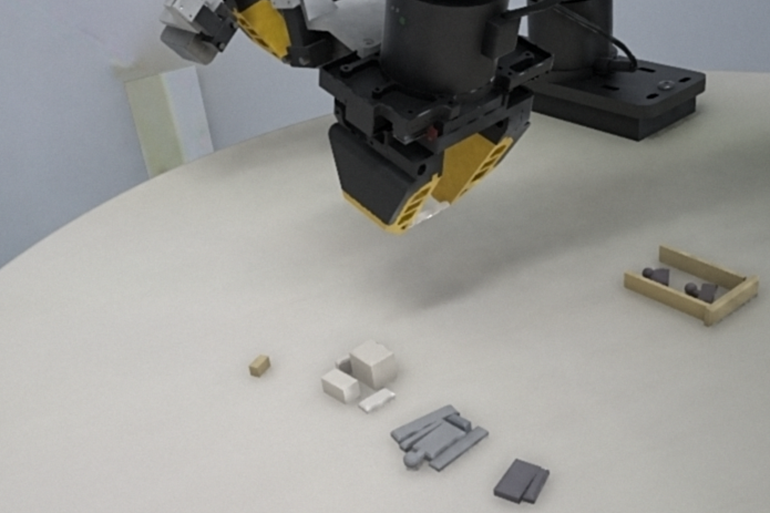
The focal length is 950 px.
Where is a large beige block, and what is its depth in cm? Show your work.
Location: (368, 362)
Edge pixels: (361, 344), (385, 384)
Apparent size = sqrt((385 - 361)^2 + (384 - 344)^2) = 47 px
Physical size ≈ 2.4 cm
Depth = focal length * physical size / apparent size = 950 * 2.4 / 47 = 48.5 cm
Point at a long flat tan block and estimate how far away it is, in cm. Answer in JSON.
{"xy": [698, 265], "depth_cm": 51.7}
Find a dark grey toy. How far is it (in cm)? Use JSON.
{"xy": [442, 434], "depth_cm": 44.2}
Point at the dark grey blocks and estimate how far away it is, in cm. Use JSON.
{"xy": [520, 475], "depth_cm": 41.2}
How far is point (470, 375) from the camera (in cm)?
48.4
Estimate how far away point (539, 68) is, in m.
0.464
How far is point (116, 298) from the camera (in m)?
0.612
